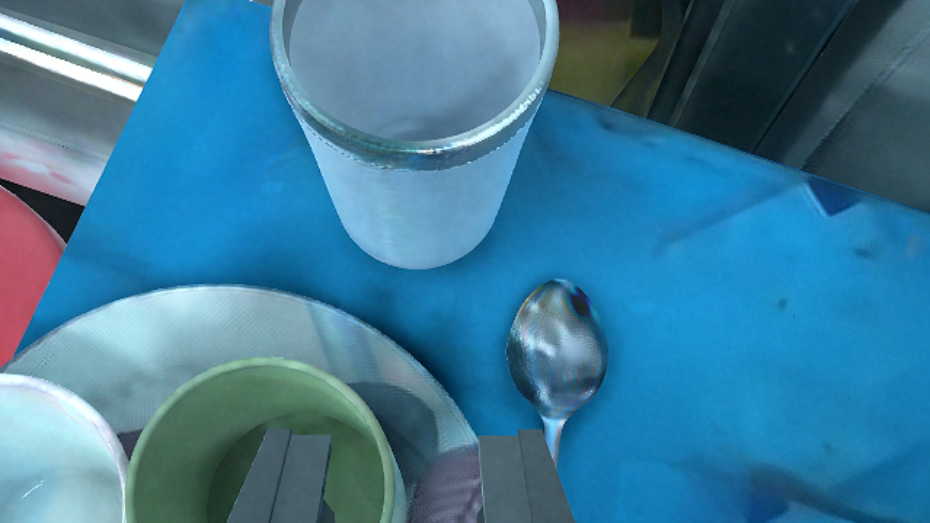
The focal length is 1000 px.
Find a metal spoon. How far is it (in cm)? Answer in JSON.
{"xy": [568, 340], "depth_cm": 41.2}
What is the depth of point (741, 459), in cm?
40.0
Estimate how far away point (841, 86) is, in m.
0.577
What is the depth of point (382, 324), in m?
0.415
